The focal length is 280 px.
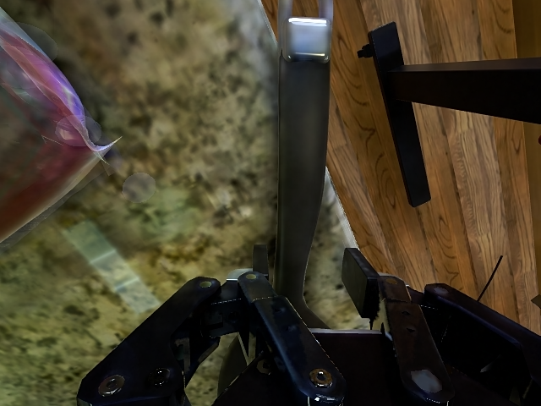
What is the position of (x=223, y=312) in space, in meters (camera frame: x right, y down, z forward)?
(-0.019, 0.043, 0.112)

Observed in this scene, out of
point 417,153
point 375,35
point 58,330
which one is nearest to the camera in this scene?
point 58,330

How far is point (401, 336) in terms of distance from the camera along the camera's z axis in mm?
82

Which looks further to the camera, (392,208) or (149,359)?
(392,208)

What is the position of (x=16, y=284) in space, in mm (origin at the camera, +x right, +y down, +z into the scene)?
(-152, 49, 170)

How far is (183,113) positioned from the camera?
136mm

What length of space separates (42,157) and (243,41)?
0.297 feet

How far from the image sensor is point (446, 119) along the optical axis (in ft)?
3.478

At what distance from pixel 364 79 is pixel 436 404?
1.079 m

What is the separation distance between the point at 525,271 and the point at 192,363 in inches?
71.45

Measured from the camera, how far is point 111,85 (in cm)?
12.9

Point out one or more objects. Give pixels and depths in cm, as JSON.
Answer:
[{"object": "spatula", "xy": [298, 163], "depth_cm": 13.5}]

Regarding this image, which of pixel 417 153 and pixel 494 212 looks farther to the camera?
pixel 494 212

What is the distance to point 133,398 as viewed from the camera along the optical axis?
0.064 m

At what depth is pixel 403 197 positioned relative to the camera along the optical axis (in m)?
1.182

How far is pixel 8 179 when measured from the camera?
0.097 meters

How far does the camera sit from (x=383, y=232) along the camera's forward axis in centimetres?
124.5

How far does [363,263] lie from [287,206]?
0.158ft
